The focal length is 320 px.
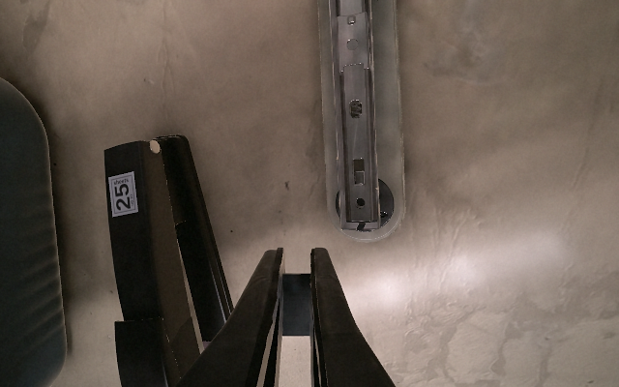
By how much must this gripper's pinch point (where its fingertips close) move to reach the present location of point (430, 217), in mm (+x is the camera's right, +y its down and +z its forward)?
(63, -12, 47)

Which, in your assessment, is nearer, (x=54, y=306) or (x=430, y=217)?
(x=430, y=217)

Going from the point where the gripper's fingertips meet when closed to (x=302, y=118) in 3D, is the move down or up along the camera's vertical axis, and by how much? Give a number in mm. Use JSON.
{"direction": "up", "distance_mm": 61}

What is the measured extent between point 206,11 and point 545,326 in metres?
0.23

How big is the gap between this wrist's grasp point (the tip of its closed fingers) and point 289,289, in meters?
0.009

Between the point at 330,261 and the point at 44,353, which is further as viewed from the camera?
the point at 44,353

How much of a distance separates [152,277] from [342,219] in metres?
0.09

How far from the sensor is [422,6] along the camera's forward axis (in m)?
0.14

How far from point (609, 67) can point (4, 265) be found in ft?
0.99

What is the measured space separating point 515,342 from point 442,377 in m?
0.04

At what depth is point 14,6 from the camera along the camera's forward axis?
7.53 inches

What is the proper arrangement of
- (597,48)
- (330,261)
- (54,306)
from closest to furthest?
1. (330,261)
2. (597,48)
3. (54,306)

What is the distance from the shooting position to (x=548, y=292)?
147 mm

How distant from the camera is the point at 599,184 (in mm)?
135

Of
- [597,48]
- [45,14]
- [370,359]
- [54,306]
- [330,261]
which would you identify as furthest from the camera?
[54,306]

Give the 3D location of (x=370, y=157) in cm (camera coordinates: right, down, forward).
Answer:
(2.5, -1.5, 13.2)

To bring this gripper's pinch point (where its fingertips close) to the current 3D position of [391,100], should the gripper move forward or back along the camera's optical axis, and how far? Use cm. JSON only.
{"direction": "forward", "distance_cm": 3.3}

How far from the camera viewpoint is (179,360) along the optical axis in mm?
150

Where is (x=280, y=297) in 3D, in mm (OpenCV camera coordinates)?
(-9, 33, 100)

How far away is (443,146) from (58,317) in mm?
261

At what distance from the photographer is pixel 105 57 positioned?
18.2 cm

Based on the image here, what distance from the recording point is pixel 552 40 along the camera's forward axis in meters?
0.13

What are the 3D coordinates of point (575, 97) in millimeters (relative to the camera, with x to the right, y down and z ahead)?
(110, -40, 131)

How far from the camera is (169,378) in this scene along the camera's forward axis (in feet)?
0.46

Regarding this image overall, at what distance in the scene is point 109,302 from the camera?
0.703 ft

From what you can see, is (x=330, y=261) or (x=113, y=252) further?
(x=113, y=252)

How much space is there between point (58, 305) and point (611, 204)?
0.31 m
